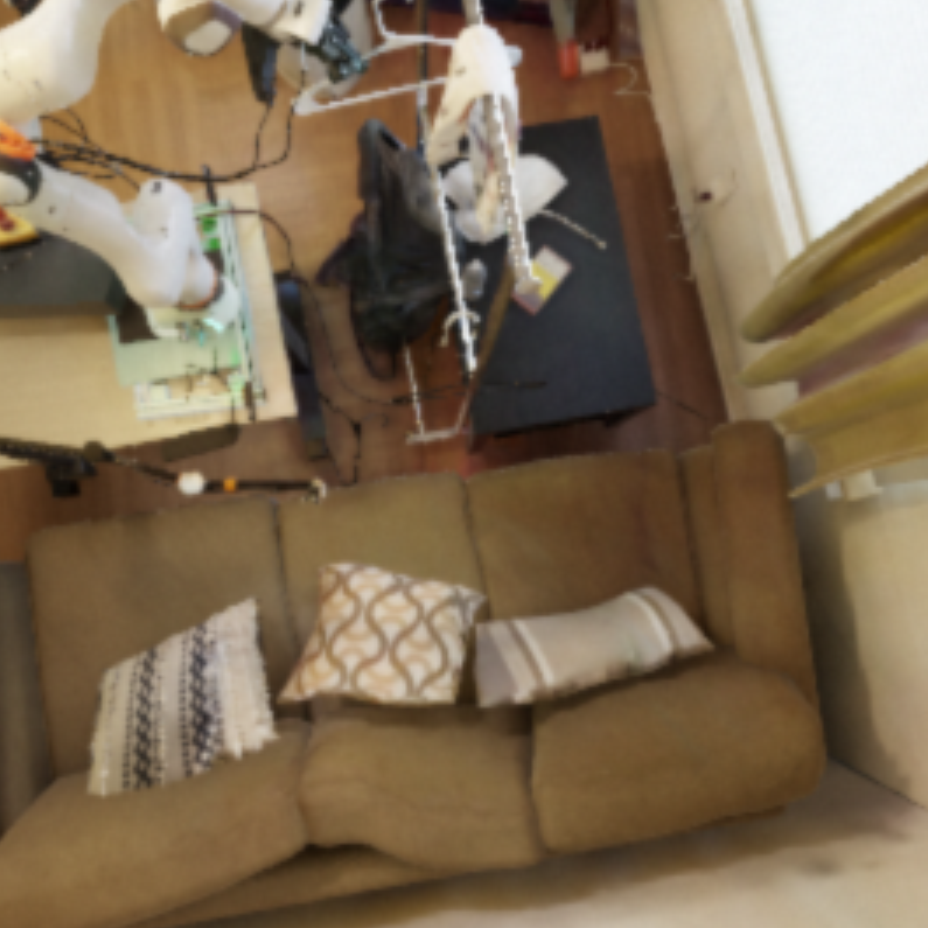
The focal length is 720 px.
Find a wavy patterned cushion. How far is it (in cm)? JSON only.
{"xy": [372, 628], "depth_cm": 184.8}
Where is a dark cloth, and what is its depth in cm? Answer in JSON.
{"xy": [414, 281], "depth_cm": 222.9}
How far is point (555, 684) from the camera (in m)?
1.795
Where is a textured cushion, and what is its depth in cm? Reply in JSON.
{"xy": [169, 684], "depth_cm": 182.1}
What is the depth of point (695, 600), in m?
2.095
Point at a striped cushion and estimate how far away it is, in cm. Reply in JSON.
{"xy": [607, 646], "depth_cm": 185.1}
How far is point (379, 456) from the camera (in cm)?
254.0
